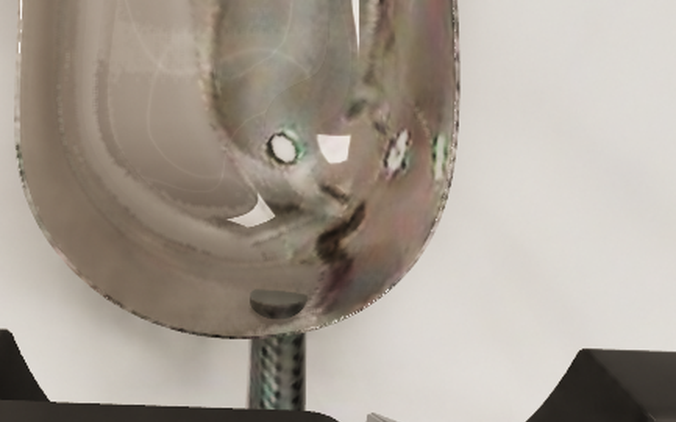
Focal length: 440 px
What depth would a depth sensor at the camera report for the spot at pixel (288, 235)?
0.145 m
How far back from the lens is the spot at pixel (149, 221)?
0.128 m
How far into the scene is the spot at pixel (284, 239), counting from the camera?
0.145 m
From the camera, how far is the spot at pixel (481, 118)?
0.157 m
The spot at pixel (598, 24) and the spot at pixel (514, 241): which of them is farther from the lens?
the spot at pixel (514, 241)
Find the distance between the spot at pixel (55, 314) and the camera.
0.142 m
